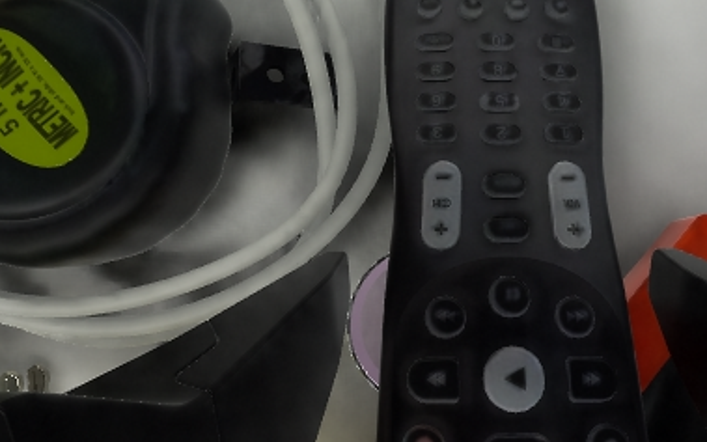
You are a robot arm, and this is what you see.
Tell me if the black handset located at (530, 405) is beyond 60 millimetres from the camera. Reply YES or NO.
YES
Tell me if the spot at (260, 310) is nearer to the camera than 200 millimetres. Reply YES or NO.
YES
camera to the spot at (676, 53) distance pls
It's 130 millimetres away.
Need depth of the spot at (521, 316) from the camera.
It's about 96 millimetres away.
